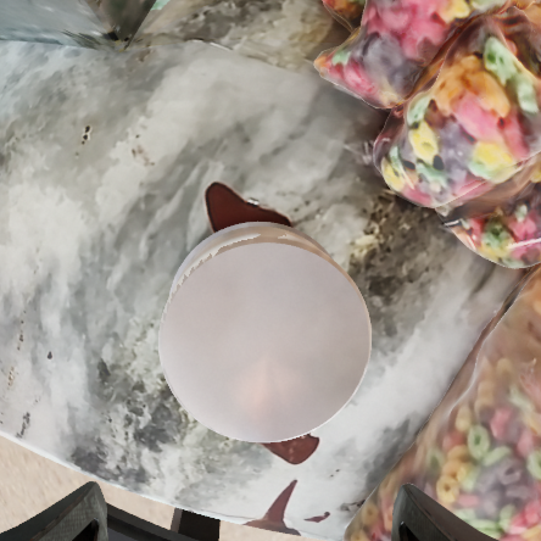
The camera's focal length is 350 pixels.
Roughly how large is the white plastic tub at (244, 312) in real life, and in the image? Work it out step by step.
Physical size ≈ 10.0 cm
Edges: (232, 438), (301, 231)
Apparent size = √((301 − 232)² + (438 − 231)²) = 218 px
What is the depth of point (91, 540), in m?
0.09
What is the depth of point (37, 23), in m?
0.14
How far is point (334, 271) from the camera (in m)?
0.14
